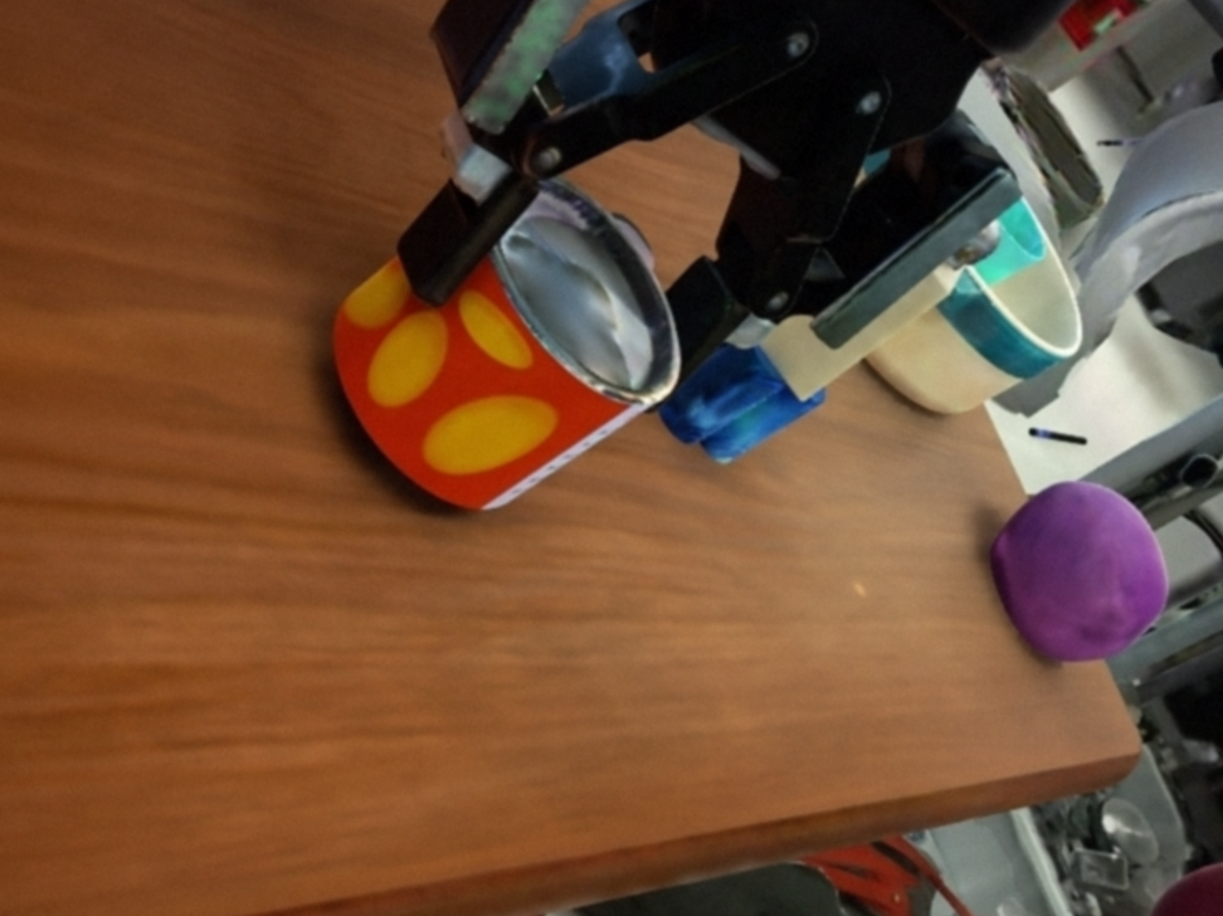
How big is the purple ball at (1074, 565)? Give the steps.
True size ≈ 6.8 cm
Edge pixels: (1030, 499), (1129, 647)
Apparent size = √((1129 - 1030)² + (647 - 499)²) = 178 px
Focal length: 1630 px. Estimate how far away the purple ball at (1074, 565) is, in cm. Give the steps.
Depth = focal length · true size / apparent size = 1630 · 6.8 / 178 = 62.3 cm
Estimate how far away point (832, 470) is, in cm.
58.4
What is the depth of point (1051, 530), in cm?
62.8
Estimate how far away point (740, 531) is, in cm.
51.3
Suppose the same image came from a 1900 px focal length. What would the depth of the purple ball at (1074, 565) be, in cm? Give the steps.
Depth = focal length · true size / apparent size = 1900 · 6.8 / 178 = 72.6 cm
